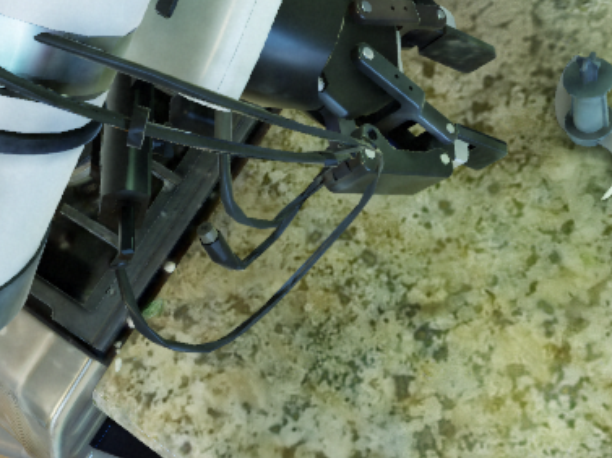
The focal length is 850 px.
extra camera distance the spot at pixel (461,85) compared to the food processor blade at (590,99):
9.3 cm
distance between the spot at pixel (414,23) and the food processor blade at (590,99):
12.9 cm
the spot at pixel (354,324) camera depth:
53.6 cm
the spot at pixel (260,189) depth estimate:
59.8 cm
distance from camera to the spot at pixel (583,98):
49.0 cm
